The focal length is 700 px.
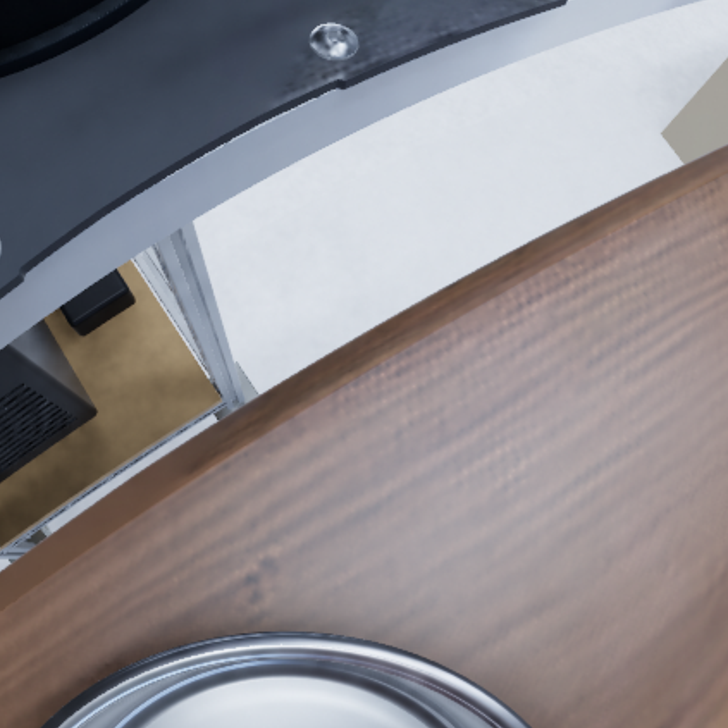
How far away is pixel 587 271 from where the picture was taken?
0.143 meters

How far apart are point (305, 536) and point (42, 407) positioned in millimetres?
421

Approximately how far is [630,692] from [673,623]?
0.017 metres

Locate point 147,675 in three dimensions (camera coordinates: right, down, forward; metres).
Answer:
(-0.030, 0.042, 0.086)

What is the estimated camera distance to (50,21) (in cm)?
10.7

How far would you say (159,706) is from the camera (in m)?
0.109

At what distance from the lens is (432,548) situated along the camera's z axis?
0.407ft

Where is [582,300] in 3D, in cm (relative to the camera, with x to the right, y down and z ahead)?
(4.5, -1.5, 14.1)

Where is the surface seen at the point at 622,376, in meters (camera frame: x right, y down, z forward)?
(0.053, 0.000, 0.138)

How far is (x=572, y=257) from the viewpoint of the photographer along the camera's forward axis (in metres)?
0.144

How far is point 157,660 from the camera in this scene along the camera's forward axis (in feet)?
0.284

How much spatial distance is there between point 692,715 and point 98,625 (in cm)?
12.2

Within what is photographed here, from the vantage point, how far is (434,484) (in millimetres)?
127

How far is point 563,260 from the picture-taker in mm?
143

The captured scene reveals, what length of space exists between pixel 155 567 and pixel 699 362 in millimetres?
120

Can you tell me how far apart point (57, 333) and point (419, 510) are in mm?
549

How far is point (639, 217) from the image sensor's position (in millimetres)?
149
